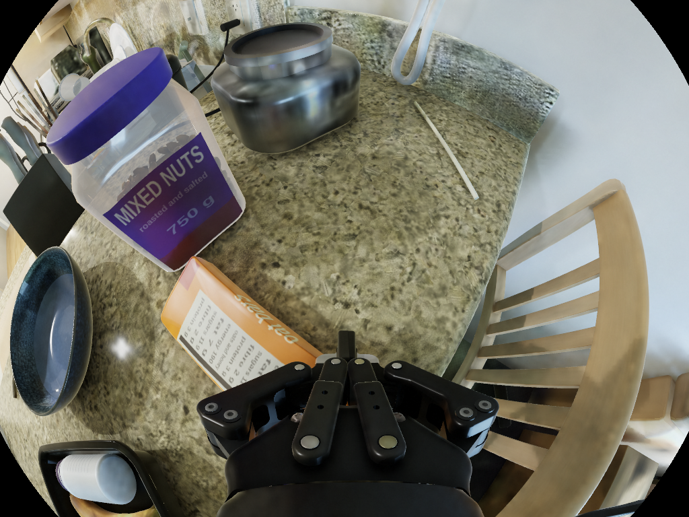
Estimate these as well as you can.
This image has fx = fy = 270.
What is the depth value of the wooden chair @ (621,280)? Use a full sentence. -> In camera coordinates, the wooden chair @ (621,280) has a depth of 17.2 centimetres.
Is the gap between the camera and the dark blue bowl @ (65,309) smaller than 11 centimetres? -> nope
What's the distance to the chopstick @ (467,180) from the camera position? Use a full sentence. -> From where the picture was taken, the chopstick @ (467,180) is about 26.1 centimetres away.
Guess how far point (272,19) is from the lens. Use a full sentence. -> The distance from the camera to point (272,19) is 35.5 centimetres.
